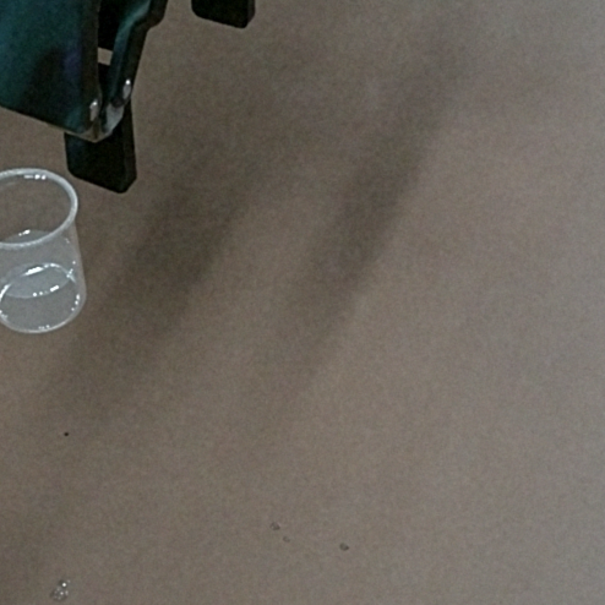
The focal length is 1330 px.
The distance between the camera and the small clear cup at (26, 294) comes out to 22.6 inches.
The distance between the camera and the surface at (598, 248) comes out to 25.1 inches.
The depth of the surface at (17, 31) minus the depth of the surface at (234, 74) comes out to -14.7 inches.
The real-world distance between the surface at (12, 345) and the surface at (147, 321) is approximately 2.4 inches.
